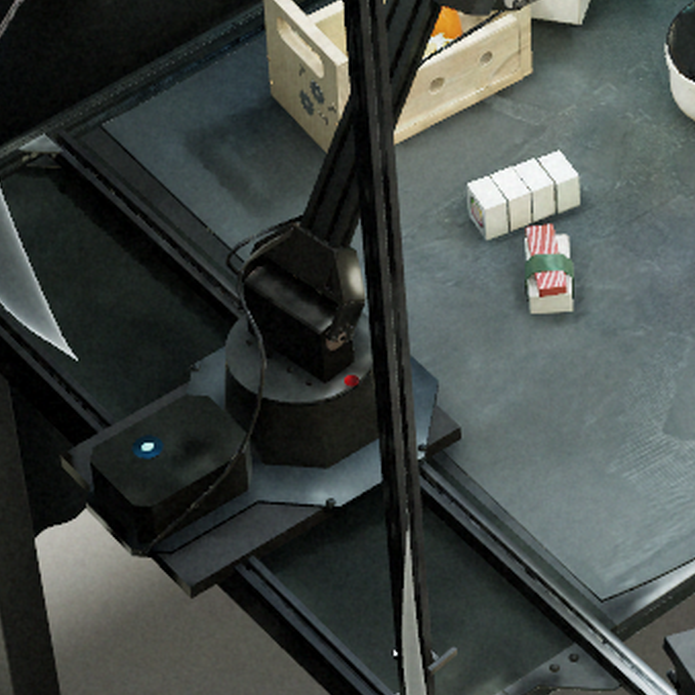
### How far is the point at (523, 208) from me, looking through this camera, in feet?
12.9 ft

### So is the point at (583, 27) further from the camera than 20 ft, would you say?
No

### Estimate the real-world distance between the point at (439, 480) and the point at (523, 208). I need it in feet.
1.0 ft

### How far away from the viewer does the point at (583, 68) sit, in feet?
13.3 ft

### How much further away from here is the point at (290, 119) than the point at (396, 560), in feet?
2.2 ft

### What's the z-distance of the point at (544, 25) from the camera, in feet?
13.5 ft

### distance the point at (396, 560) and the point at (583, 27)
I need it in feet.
2.8 ft

